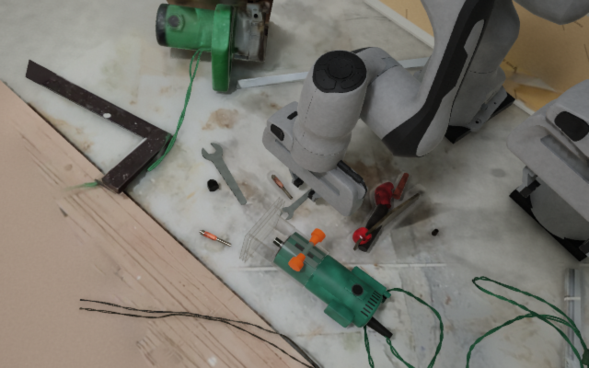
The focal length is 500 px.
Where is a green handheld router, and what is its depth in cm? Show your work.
Position in the image: (344, 308)
Edges: (254, 223), (391, 334)
Span in the image = √((391 - 254)² + (334 - 223)²) = 176 px
Physical span ≈ 26.9 cm
Depth = focal length · physical span / span in the image = 500 · 26.9 / 176 = 76.4 cm
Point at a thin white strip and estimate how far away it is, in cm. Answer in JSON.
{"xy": [301, 78], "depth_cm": 107.1}
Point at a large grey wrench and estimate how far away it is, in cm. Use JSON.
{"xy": [211, 156], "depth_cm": 93.2}
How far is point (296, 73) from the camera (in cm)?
107.7
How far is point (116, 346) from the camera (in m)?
0.72
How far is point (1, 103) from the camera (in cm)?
91.5
